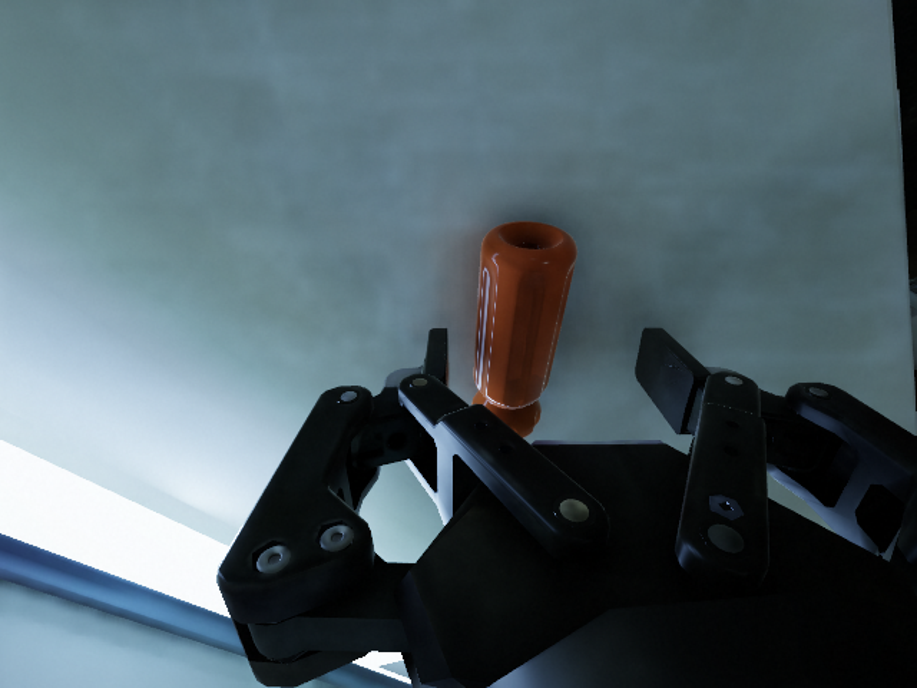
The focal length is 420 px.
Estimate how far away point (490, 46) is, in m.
0.12
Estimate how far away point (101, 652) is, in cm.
20.9
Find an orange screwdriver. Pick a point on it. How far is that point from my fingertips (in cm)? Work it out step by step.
Where the fingertips would meet: pixel (539, 341), depth ≈ 17.0 cm
Orange screwdriver: pixel (506, 293), depth ≈ 13.0 cm
Forward = object depth - fingertip depth = 13.0 - 17.0 = -4.0 cm
Right of the fingertips ≈ -1.8 cm
Down from the fingertips ≈ -1.4 cm
Total distance = √(forward² + right² + down²) = √((-4.0)² + (-1.8)² + (-1.4)²) = 4.6 cm
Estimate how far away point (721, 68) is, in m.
0.12
